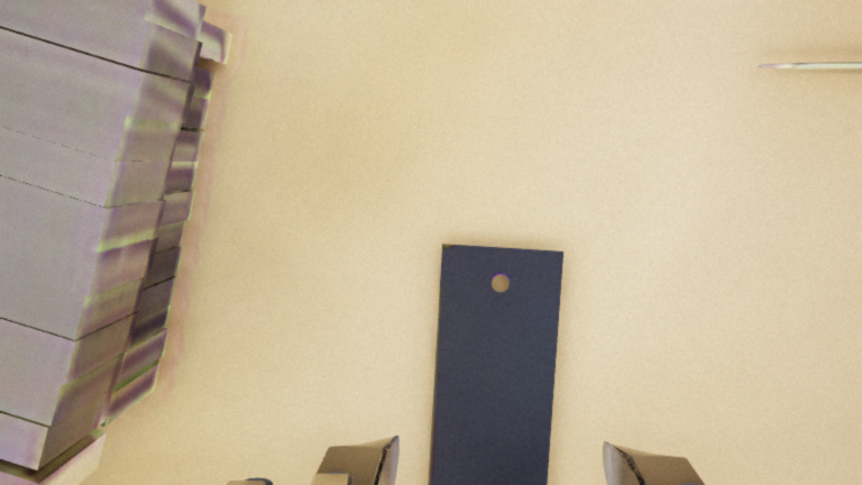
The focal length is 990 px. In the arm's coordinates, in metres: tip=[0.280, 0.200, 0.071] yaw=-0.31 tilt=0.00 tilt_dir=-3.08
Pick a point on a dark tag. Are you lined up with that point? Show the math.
Dark tag: at (516, 329)
Going straight down, the gripper lands at: (497, 418)
Gap right in the picture ≈ 0.005 m
Gap up in the picture ≈ 0.024 m
Picture right, in the arm's axes = (cos(yaw), sin(yaw)) = (cos(-0.31), sin(-0.31)) = (0.952, -0.305)
Picture up, in the arm's axes = (-sin(yaw), cos(yaw)) = (0.305, 0.952)
Move = gap right × picture right + gap up × picture up = 0.005 × (0.952, -0.305) + 0.024 × (0.305, 0.952) = (0.012, 0.021) m
New position = tip + move = (0.280, 0.200) + (0.012, 0.021) = (0.292, 0.221) m
Distance to move = √(0.012² + 0.021²) = 0.024 m
Lined up (within 0.02 m)? 0.024 ≥ 0.02, so no
